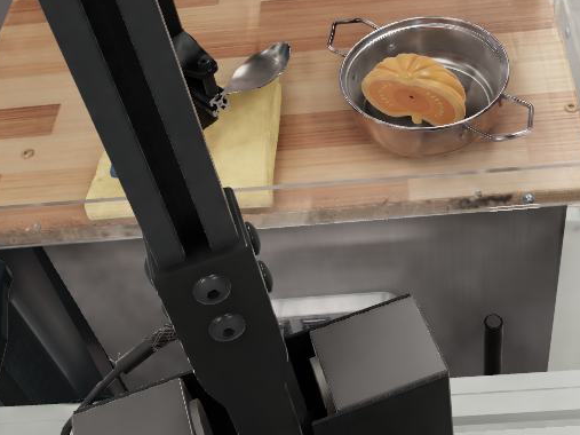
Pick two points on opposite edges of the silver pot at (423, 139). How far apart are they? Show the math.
Physical span ≈ 9.5 cm
Opposite edges: (341, 89), (507, 84)
Span in pixels = √((507 − 341)² + (89 − 84)²) = 166 px
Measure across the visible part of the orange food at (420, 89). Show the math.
Physical span ≈ 5.6 cm
Opposite edges: (368, 74), (464, 103)
Span in pixels = √((464 − 368)² + (103 − 74)²) = 100 px
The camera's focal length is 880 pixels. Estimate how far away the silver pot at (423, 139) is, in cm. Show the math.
Depth = focal length × physical span / span in pixels = 880 × 9.5 / 166 = 50.4 cm
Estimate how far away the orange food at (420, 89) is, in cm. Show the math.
Depth = focal length × physical span / span in pixels = 880 × 5.6 / 100 = 49.3 cm
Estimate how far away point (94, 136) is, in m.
0.549
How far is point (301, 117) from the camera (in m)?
0.537
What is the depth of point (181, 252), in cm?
20.2
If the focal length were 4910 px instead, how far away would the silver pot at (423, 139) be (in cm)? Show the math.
Depth = focal length × physical span / span in pixels = 4910 × 9.5 / 166 = 281.0 cm
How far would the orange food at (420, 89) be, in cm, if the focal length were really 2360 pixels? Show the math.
Depth = focal length × physical span / span in pixels = 2360 × 5.6 / 100 = 132.2 cm
